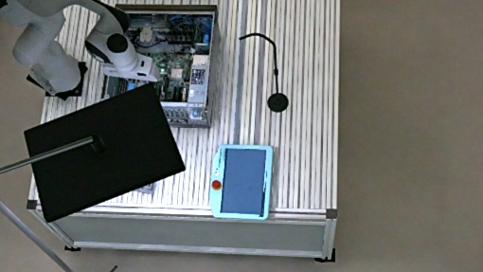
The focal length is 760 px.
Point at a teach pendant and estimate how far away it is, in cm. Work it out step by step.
Pixel: (233, 190)
Edges: (210, 179), (270, 183)
Span in pixels = √((270 - 210)² + (183 - 179)²) = 60 px
True span ≈ 23.0 cm
Depth = focal length · true span / span in pixels = 760 · 23.0 / 60 = 291.3 cm
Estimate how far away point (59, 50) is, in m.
2.952
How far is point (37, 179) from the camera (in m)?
2.136
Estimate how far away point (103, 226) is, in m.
3.230
